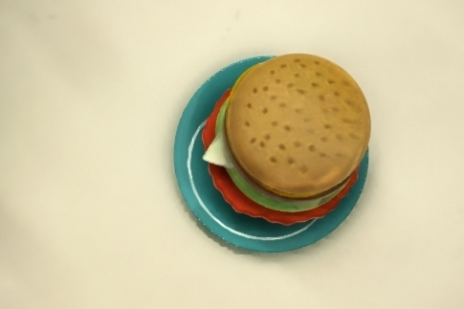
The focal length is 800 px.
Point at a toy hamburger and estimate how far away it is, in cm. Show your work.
Pixel: (291, 115)
Opposite edges: (248, 72), (350, 173)
Size in pixels = sqrt((350 - 248)^2 + (173 - 72)^2) = 144 px
Actual size: about 6.6 cm
Distance = focal length * actual size / size in pixels = 800 * 6.6 / 144 = 36.7 cm
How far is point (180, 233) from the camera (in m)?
0.422
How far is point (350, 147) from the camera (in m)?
0.362
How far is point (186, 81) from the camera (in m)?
0.432
